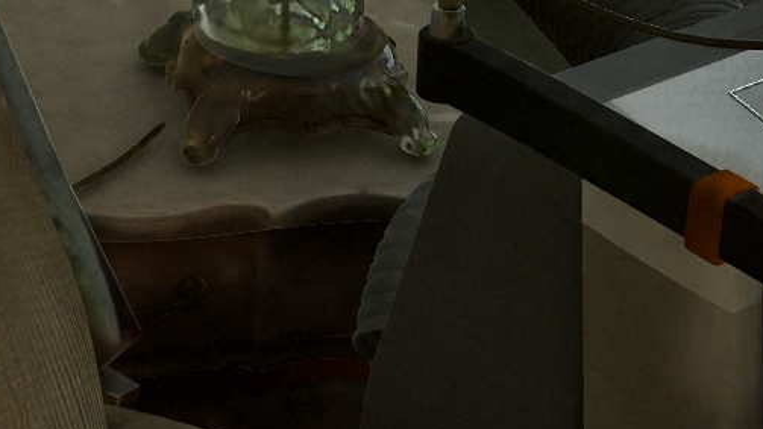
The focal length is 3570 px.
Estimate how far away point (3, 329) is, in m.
1.976
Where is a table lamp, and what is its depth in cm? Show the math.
Location: (304, 52)
Opposite edges: (167, 83), (407, 73)
Size in the image = √((407 - 167)² + (83 - 73)²) = 240 px
Real size ≈ 16.9 cm
Distance = focal length · real size / size in the image = 3570 · 16.9 / 240 = 251.4 cm
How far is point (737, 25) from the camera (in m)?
2.135
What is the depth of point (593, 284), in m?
1.953
